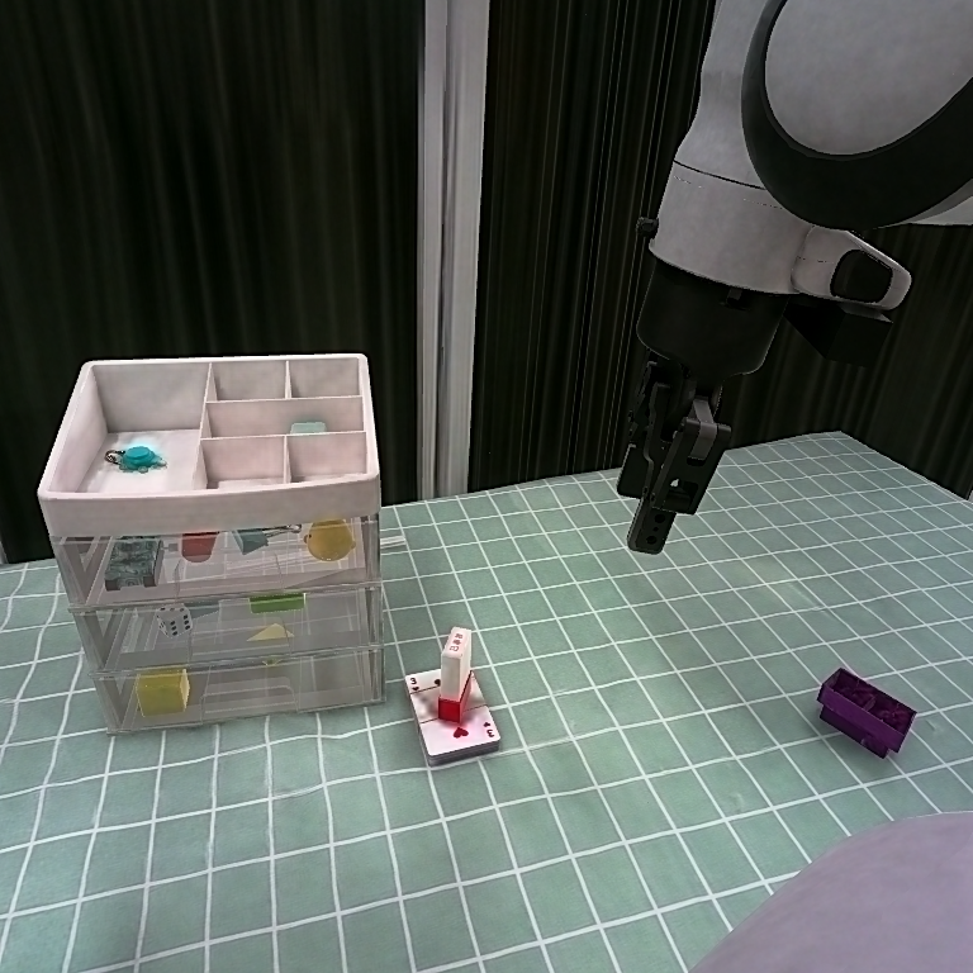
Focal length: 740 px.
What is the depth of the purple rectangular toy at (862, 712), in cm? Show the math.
Real size ≈ 4.4 cm
Edge pixels: (848, 736), (877, 688)
Apparent size = √((877 − 848)² + (736 − 688)²) = 56 px
Depth = focal length × real size / apparent size = 740 × 4.4 / 56 = 58.1 cm
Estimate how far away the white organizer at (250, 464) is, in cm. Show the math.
Real size ≈ 28.2 cm
Edge pixels: (194, 358), (234, 720)
Apparent size = √((234 − 194)² + (720 − 358)²) = 364 px
Depth = focal length × real size / apparent size = 740 × 28.2 / 364 = 57.3 cm
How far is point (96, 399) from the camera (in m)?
0.569
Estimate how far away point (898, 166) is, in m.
0.230
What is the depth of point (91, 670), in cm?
52.9
